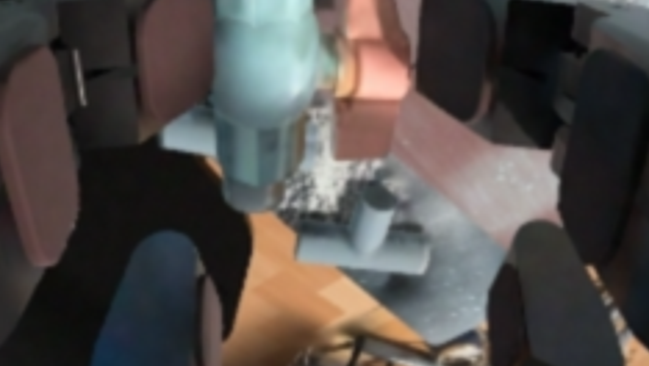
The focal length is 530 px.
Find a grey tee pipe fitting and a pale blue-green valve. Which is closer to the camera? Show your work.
Grey tee pipe fitting: pixel (373, 245), depth ≈ 31.8 cm
Pale blue-green valve: pixel (259, 37), depth ≈ 12.9 cm
Depths: 12.9 < 31.8
Closer to the camera: pale blue-green valve
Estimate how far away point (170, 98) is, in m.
0.117
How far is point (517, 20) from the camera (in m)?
0.099
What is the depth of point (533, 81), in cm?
10.4
